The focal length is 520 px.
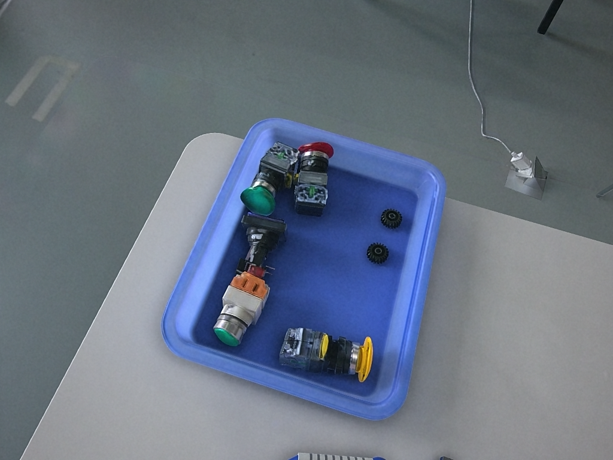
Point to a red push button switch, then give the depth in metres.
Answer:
(306, 196), 0.535 metres

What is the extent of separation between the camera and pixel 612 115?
1.717m

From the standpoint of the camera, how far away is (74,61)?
163.8cm

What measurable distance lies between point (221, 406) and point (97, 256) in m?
0.981

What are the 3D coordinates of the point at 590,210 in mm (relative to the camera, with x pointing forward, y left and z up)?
(1518, -828, 57)

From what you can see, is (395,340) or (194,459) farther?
(395,340)

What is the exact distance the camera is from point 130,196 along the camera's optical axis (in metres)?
1.413

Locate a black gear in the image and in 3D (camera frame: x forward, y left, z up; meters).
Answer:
[381, 254], at (0.530, -0.076, -0.025)

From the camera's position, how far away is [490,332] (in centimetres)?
50.8

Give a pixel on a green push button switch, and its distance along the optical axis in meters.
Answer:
(257, 196), 0.520 meters

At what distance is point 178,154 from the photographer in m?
1.494

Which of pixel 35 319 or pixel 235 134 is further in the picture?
pixel 235 134

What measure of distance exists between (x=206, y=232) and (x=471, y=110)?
1390 millimetres

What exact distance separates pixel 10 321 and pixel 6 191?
1.228ft

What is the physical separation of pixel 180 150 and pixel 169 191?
3.241 ft

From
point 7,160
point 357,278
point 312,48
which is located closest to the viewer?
point 357,278

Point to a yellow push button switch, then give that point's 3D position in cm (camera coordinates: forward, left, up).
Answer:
(299, 343), at (44.7, 0.6, -9.7)

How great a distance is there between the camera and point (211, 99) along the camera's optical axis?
160.8cm

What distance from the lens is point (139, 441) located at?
43.4 centimetres

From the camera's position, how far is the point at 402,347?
18.07 inches

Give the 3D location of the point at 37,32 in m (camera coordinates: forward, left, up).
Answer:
(1.687, 0.872, 0.641)
